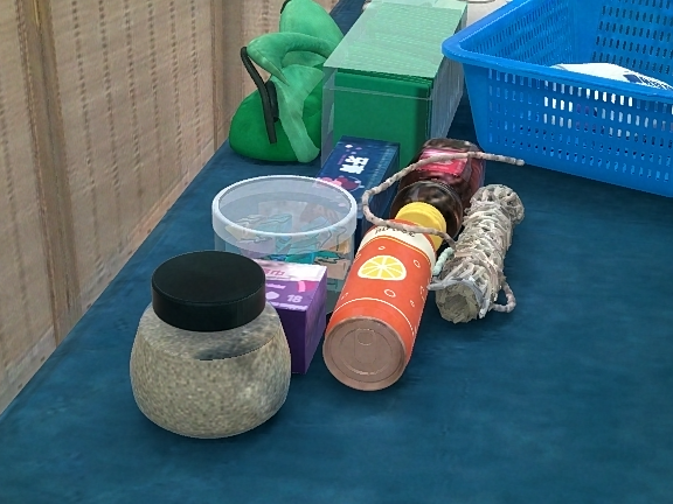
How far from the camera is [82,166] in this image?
77.25 inches

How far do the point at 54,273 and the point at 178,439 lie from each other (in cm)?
125.9

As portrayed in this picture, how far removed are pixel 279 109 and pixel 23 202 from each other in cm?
85.6

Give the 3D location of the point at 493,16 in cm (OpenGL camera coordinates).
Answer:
(14.9, 22.4, -116.3)

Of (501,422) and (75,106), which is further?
(75,106)

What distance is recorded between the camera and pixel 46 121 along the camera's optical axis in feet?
6.052

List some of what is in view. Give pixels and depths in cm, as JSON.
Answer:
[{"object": "orange drink container", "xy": [383, 260], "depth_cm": 81.5}, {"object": "blue basket", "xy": [513, 86], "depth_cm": 106.2}, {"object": "jar", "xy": [228, 384], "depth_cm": 69.9}]

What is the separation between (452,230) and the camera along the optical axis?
3.068 ft

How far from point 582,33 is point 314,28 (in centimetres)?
30.2

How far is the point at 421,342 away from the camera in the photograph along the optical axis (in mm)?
832

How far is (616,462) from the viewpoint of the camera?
2.351ft

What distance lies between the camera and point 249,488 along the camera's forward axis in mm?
688

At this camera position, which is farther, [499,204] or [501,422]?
[499,204]

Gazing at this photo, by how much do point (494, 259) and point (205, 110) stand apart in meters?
1.468

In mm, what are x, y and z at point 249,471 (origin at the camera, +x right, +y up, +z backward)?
(-50, -126, -702)

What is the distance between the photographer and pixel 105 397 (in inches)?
30.13

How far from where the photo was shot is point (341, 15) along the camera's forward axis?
1514 mm

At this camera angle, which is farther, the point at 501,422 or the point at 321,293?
the point at 321,293
